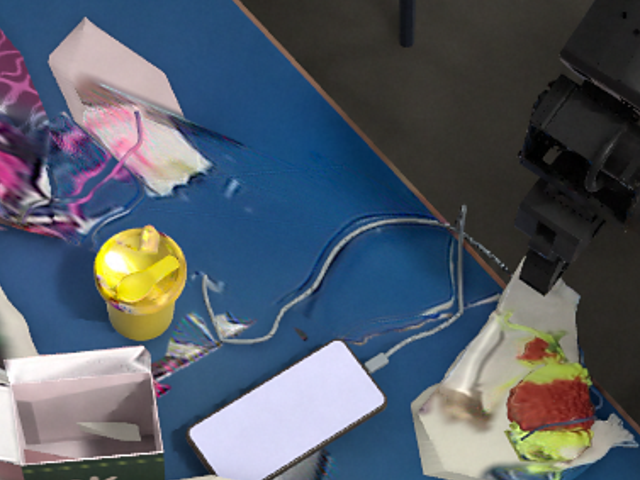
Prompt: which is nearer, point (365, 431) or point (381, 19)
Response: Point (365, 431).

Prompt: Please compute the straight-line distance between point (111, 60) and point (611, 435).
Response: 56 cm.

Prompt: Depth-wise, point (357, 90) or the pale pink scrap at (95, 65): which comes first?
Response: The pale pink scrap at (95, 65).

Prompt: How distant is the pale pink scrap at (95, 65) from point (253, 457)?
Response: 41 cm.

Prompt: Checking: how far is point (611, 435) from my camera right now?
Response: 176 cm.

